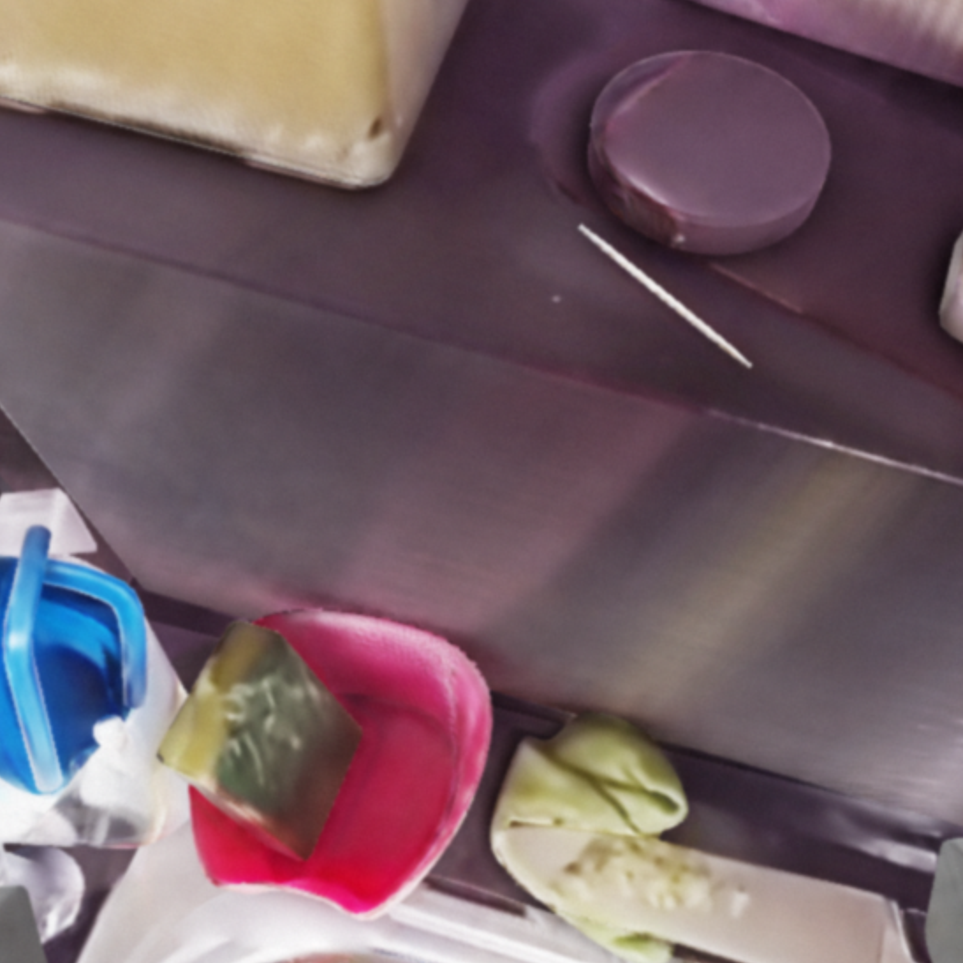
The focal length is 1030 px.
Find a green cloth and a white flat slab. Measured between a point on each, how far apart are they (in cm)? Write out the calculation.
Green cloth: at (618, 798), depth ~ 47.4 cm
White flat slab: at (805, 926), depth ~ 46.3 cm
Difference in the image plane ~ 10.0 cm
Depth difference = 47.4 - 46.3 = 1.1 cm
Total distance = sqrt(difference in the image plane**2 + depth difference**2) = sqrt(10.0**2 + 1.1**2) = 10.1 cm
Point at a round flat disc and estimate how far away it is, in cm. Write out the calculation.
Pixel: (708, 189)
Opposite edges: (591, 123), (823, 181)
Apparent size = sqrt((823 - 591)**2 + (181 - 123)**2) = 239 px
Actual size ~ 6.6 cm
Distance from the camera = focal length * actual size / apparent size = 1030 * 6.6 / 239 = 28.4 cm
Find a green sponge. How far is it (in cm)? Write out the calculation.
Pixel: (298, 754)
Opposite edges: (226, 814), (310, 669)
Apparent size = sqrt((310 - 226)**2 + (814 - 669)**2) = 168 px
Actual size ~ 6.8 cm
Distance from the camera = focal length * actual size / apparent size = 1030 * 6.8 / 168 = 41.7 cm
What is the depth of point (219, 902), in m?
0.468
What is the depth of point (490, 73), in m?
0.312
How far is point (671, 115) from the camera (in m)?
0.291
